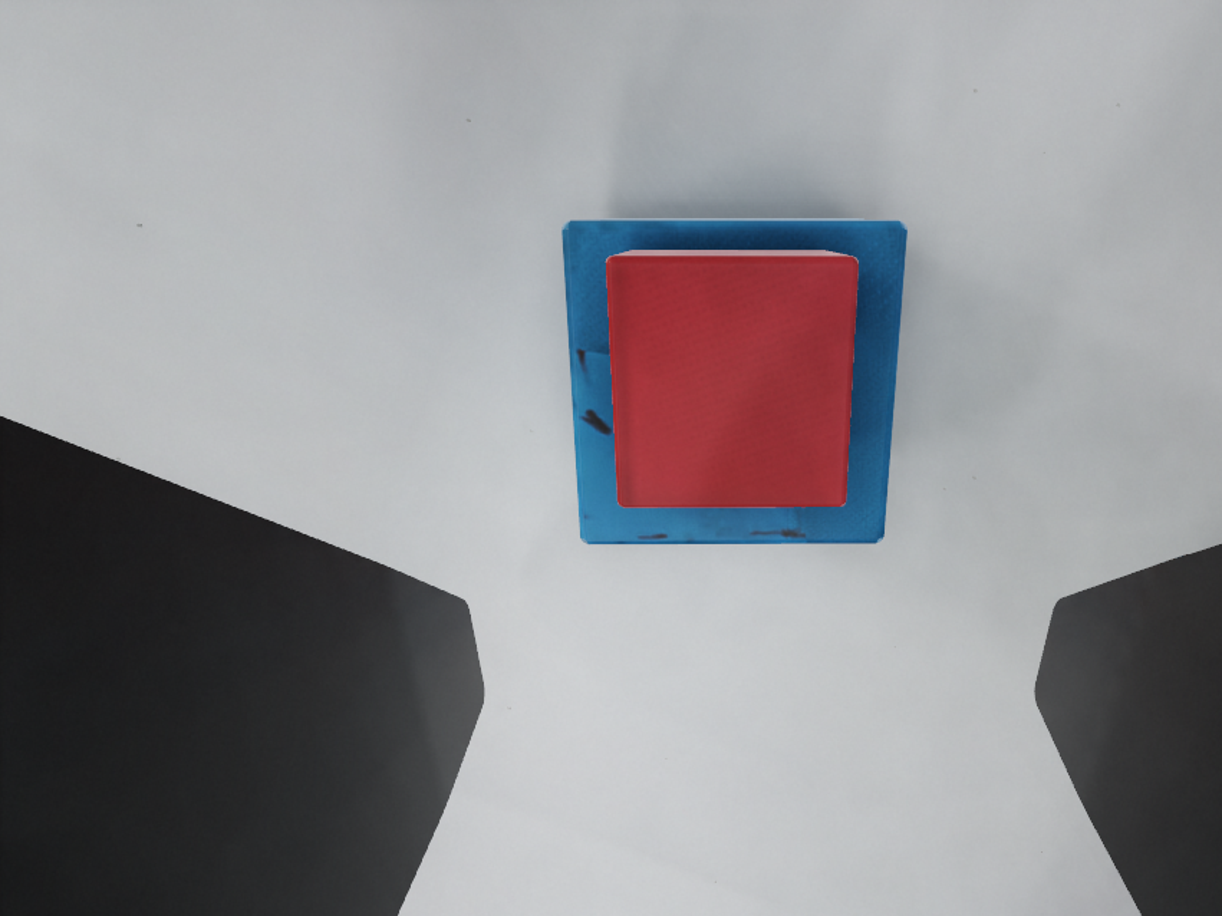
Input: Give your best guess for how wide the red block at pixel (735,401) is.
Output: 28 millimetres
